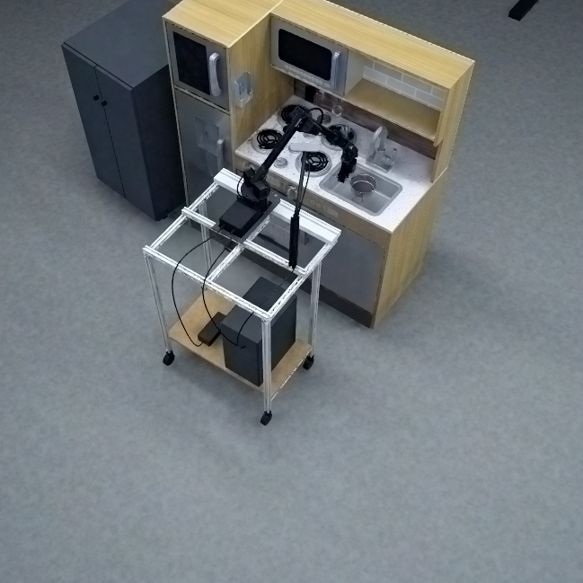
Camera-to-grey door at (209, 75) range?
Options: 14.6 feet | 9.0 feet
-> 9.0 feet
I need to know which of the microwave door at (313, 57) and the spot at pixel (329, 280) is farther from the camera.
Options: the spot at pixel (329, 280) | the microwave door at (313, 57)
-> the spot at pixel (329, 280)
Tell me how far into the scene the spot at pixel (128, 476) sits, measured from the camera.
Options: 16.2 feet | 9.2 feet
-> 9.2 feet
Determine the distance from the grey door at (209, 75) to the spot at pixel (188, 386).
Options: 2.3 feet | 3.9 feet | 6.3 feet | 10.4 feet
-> 3.9 feet
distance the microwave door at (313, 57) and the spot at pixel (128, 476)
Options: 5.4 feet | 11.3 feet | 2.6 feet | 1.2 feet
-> 5.4 feet
